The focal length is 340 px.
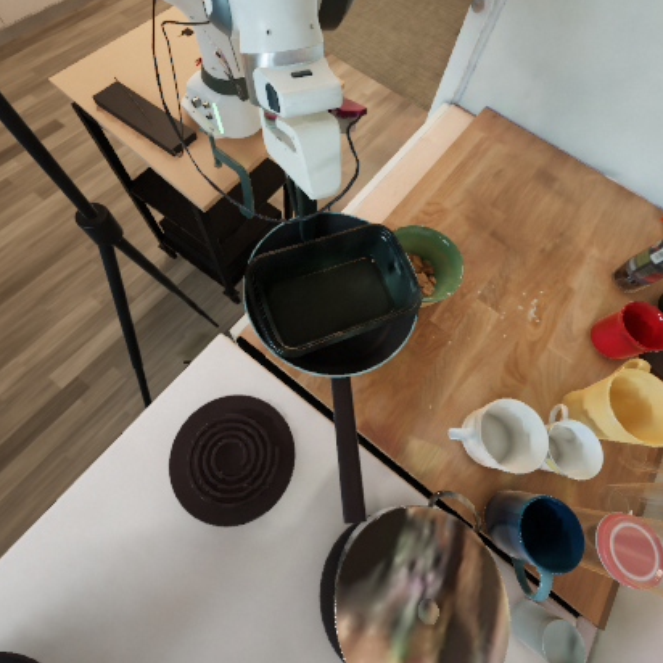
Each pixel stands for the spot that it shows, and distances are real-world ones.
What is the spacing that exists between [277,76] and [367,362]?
0.335 metres

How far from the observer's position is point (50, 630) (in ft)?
1.460

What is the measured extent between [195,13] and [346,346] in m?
0.693

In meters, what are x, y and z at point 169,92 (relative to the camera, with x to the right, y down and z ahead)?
(-0.459, -0.676, 0.960)

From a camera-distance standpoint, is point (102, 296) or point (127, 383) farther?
point (102, 296)

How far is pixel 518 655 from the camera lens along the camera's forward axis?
1.597ft

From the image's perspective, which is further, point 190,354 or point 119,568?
point 190,354

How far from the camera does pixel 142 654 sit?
17.57 inches

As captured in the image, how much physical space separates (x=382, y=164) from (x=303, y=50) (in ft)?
5.981

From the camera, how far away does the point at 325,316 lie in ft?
1.612

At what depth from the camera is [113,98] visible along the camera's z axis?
2.963 ft

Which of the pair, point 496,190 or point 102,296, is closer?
point 496,190

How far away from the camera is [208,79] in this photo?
782 mm

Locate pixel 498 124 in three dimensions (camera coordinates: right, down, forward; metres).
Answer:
(0.412, -0.512, 0.849)

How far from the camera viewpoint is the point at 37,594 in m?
0.456

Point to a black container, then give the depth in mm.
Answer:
[325, 306], 495 mm

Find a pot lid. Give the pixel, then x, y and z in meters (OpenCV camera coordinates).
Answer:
(438, 599), at (0.127, 0.319, 0.412)

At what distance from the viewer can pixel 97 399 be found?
1.398 m

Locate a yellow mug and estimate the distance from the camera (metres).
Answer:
(634,409), 0.559 metres

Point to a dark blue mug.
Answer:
[528,535]

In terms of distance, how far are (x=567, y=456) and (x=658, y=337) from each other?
10.89 inches

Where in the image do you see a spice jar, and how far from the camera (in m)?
(636, 271), 0.663 m
